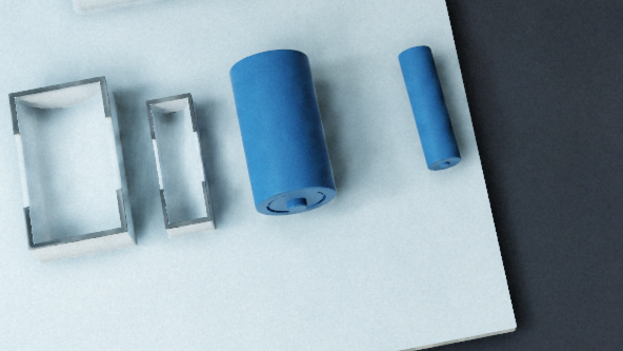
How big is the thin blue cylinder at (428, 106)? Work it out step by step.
Real size: about 5.1 cm
Opposite edges: (412, 47), (445, 168)
Apparent size = sqrt((445 - 412)^2 + (168 - 47)^2) = 125 px
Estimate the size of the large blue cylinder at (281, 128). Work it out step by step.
Real size: about 6.5 cm
Opposite edges: (266, 51), (298, 212)
Apparent size = sqrt((298 - 266)^2 + (212 - 51)^2) = 164 px
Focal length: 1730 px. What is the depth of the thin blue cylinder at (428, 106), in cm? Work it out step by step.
Distance = focal length * real size / apparent size = 1730 * 5.1 / 125 = 70.6 cm
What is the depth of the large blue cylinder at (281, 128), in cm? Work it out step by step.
Distance = focal length * real size / apparent size = 1730 * 6.5 / 164 = 68.6 cm
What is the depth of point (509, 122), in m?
0.709
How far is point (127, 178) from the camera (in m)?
0.697
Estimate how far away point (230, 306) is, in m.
0.680
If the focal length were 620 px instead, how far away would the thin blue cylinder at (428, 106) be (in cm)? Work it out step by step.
Distance = focal length * real size / apparent size = 620 * 5.1 / 125 = 25.3 cm
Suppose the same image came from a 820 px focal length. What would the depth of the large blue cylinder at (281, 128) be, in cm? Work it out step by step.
Distance = focal length * real size / apparent size = 820 * 6.5 / 164 = 32.5 cm
